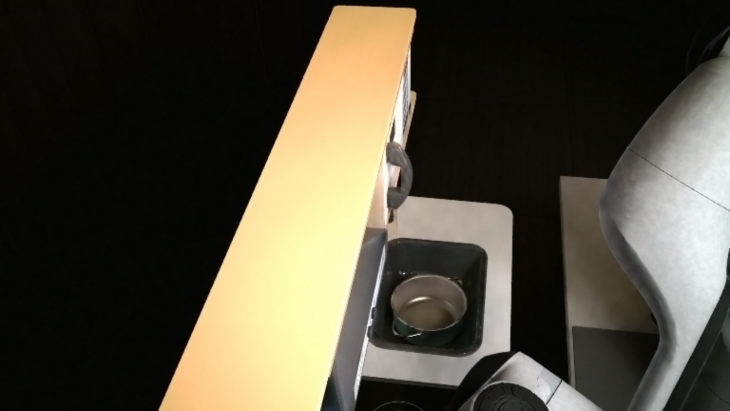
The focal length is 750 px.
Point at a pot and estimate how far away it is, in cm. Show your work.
Pixel: (436, 319)
Edges: (392, 310), (465, 310)
Apparent size = 465 - 392 = 73 px
Physical size: about 11.5 cm
Distance = focal length * physical size / apparent size = 750 * 11.5 / 73 = 118.2 cm
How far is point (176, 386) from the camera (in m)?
0.591
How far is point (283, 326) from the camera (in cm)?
63.4
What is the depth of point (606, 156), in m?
2.372
